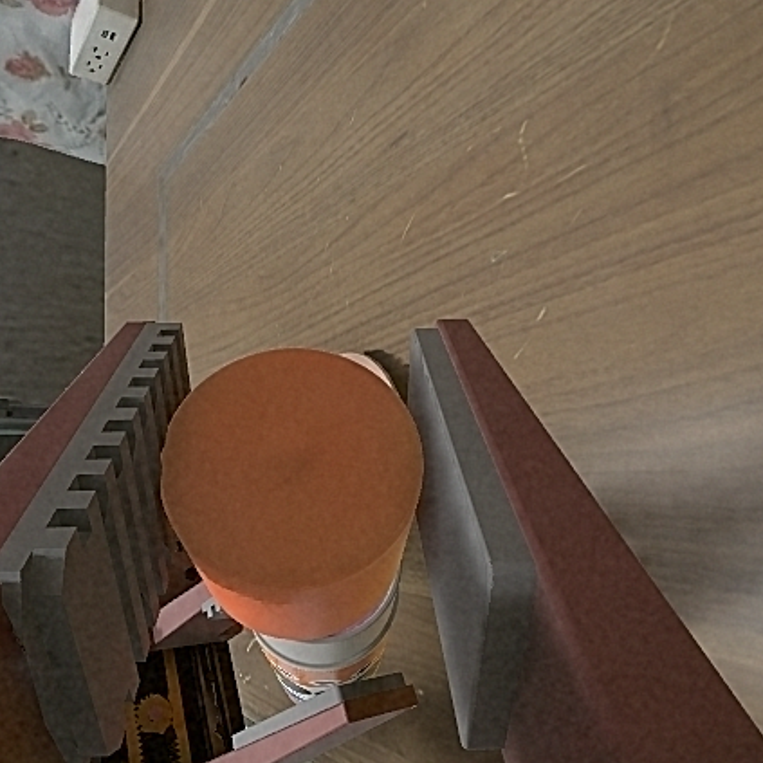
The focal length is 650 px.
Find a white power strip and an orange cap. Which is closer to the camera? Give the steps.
White power strip: at (94, 49), depth ≈ 74.5 cm
Orange cap: at (262, 460), depth ≈ 6.4 cm
Compare the depths: 6.4 < 74.5
Closer: orange cap
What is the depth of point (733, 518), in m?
0.188
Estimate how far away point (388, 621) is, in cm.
10.8
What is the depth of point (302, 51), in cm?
40.9
